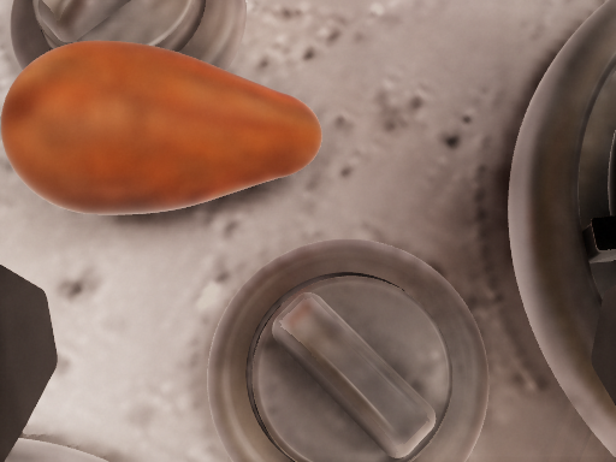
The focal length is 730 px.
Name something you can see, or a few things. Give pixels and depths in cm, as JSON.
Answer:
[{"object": "stove knob", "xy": [366, 388], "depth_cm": 11.9}, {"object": "orange vegetable", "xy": [177, 131], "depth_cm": 12.7}]

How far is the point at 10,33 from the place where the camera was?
16.8cm

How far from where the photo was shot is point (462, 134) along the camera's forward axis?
155 millimetres

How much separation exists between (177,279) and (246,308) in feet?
0.057

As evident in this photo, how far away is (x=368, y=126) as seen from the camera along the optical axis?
15.7 cm

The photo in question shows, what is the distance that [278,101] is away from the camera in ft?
0.451

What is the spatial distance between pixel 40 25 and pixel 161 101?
0.157ft

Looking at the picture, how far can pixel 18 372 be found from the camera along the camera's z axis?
8.6 centimetres

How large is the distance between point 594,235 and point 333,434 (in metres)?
0.059

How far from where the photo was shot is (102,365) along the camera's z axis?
0.473 feet

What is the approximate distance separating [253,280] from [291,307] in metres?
0.017

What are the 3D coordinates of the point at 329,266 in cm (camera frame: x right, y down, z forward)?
(0.4, 0.7, 14.2)

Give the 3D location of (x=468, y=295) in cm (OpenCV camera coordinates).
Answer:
(3.2, 1.3, 14.5)

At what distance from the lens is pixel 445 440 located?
0.132 m

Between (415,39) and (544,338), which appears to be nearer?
(544,338)

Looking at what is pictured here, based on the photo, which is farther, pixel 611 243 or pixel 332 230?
pixel 332 230

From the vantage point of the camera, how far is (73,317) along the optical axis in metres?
0.147
